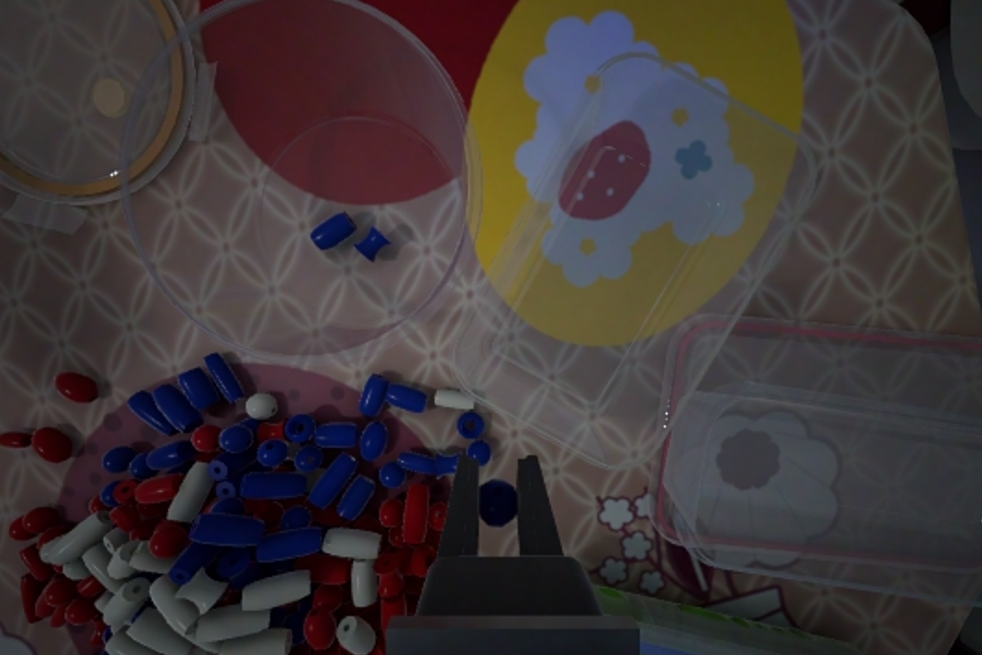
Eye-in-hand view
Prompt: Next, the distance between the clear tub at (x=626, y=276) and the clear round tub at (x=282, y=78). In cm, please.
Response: ~21.0 cm.

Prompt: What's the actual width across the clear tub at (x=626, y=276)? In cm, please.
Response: ~11.3 cm.

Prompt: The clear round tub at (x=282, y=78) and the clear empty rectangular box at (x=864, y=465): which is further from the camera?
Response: The clear empty rectangular box.

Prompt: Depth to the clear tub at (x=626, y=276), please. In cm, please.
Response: ~22.6 cm.

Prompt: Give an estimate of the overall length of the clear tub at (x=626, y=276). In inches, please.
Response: ~7.0 in.

